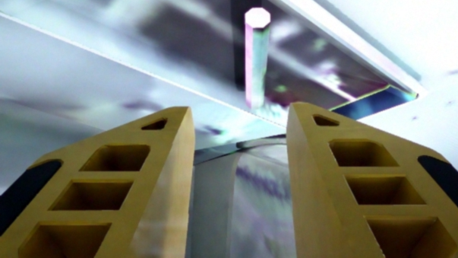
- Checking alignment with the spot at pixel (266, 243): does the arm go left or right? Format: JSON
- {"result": "right"}
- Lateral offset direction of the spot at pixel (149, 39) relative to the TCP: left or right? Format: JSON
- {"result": "left"}
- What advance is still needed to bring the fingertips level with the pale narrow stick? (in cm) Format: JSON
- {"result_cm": 3.8}
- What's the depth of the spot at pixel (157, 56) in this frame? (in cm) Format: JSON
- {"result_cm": 13.6}
